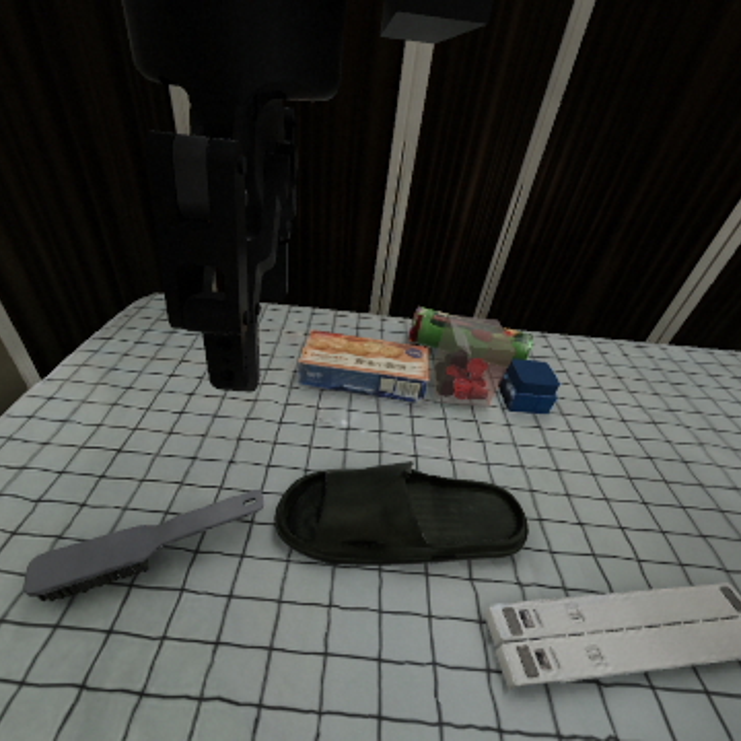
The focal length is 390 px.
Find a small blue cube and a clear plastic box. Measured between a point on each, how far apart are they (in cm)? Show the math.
Small blue cube: at (519, 392), depth ≈ 56.6 cm
Clear plastic box: at (470, 381), depth ≈ 56.2 cm
Difference across the image ≈ 7.5 cm
Depth difference = 56.6 - 56.2 = 0.4 cm
Total distance = √(difference across the image² + depth difference²) = √(7.5² + 0.4²) = 7.5 cm
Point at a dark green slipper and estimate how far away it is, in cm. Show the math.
Pixel: (464, 515)
Edges: (274, 521), (520, 506)
Span in pixels = √((520 - 274)² + (521 - 506)²) = 246 px
Actual span ≈ 27.3 cm
Distance = focal length · actual span / span in pixels = 390 · 27.3 / 246 = 43.3 cm
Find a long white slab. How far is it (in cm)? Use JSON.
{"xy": [723, 622], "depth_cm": 35.8}
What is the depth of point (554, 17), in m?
0.88
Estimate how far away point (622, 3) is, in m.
0.84
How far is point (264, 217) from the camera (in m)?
0.15
